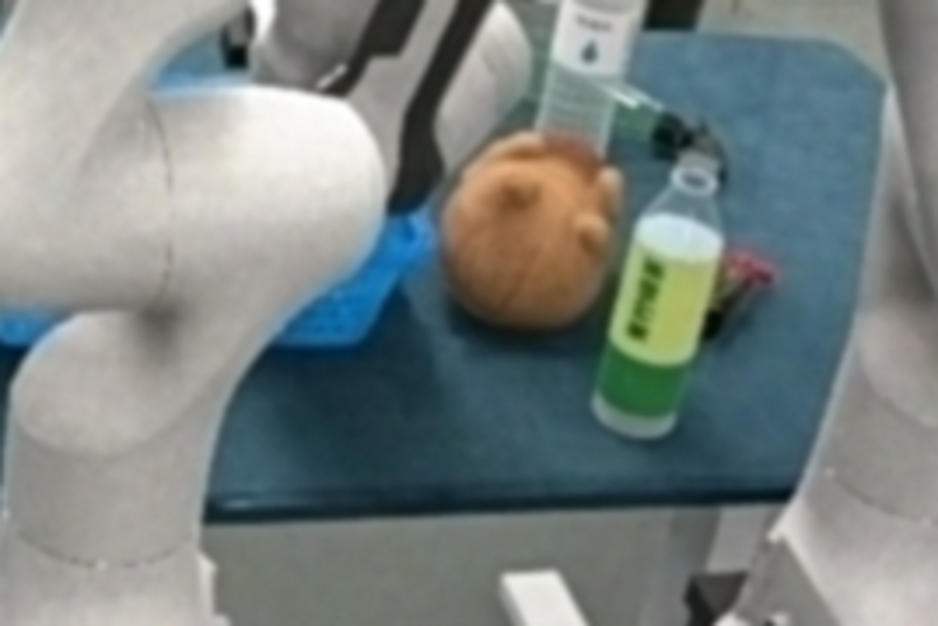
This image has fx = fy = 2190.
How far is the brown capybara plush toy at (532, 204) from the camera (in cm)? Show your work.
Real size ≈ 15.6 cm
Edge pixels: (512, 328), (544, 136)
Size in the image = √((544 - 512)² + (328 - 136)²) = 195 px
Depth = focal length × real size / size in the image = 2190 × 15.6 / 195 = 175.2 cm
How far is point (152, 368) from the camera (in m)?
1.115
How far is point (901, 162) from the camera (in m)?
1.250
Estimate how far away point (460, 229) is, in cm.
164.1
